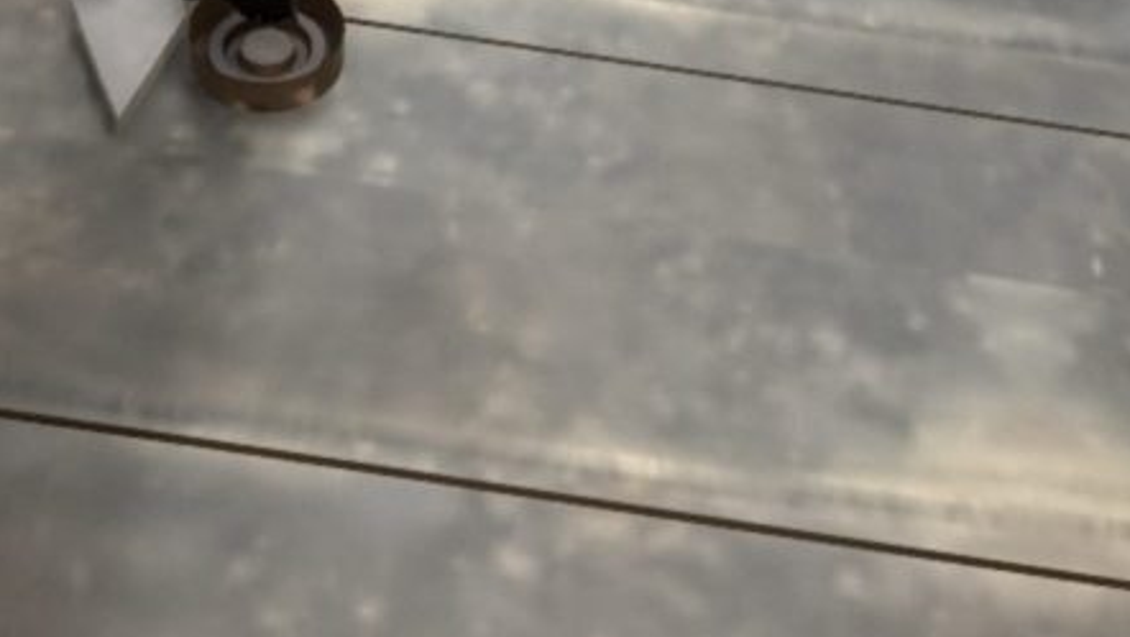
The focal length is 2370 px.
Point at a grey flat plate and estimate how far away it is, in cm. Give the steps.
Location: (126, 16)
Opposite edges: (89, 54), (186, 17)
Span in pixels = sqrt((186 - 89)^2 + (54 - 17)^2) = 104 px
True span ≈ 3.3 cm
Depth = focal length * true span / span in pixels = 2370 * 3.3 / 104 = 75.2 cm
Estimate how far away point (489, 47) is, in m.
0.76
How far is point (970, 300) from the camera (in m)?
0.70
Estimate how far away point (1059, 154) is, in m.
0.75
